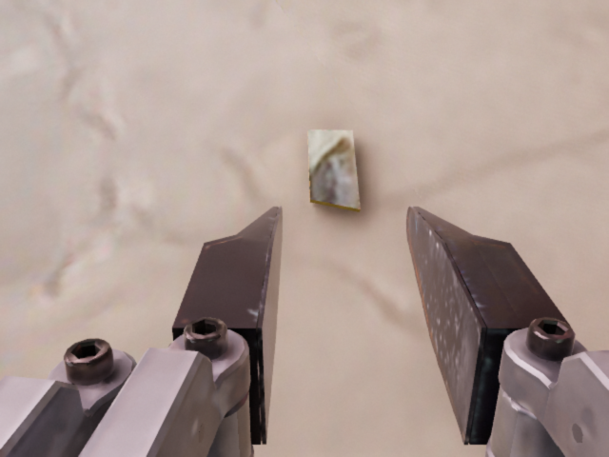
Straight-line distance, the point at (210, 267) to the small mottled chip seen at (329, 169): 8 centimeters.
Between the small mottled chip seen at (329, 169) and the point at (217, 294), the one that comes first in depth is the point at (217, 294).
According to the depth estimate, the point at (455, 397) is 9 centimeters from the camera.
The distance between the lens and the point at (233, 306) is 8 centimeters.
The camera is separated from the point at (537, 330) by 7 centimeters.
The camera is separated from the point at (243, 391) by 7 centimeters.
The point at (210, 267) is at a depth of 9 centimeters.
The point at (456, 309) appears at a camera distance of 9 centimeters.
